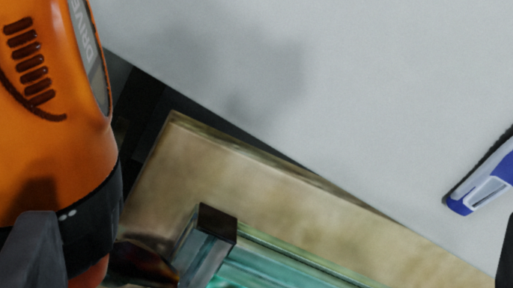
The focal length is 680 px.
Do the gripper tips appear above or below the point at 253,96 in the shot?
Below
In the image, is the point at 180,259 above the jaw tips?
No
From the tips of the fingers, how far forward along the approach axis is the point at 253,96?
Around 0.258 m
